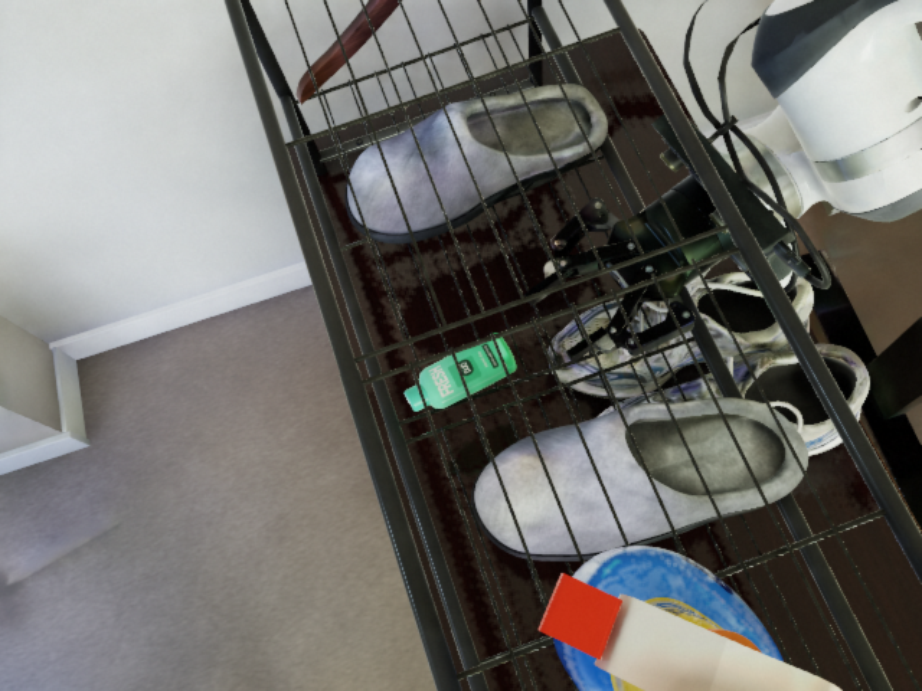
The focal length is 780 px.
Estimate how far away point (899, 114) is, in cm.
52.1
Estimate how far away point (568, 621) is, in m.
0.214
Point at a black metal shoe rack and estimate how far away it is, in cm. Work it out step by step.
Location: (330, 313)
Edge pixels: (351, 413), (779, 281)
Span in pixels = √((779 − 351)² + (413 − 281)²) = 448 px
Physical span ≈ 29.6 cm
Depth = focal length × physical span ÷ span in pixels = 780 × 29.6 ÷ 448 = 51.5 cm
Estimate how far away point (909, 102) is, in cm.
52.5
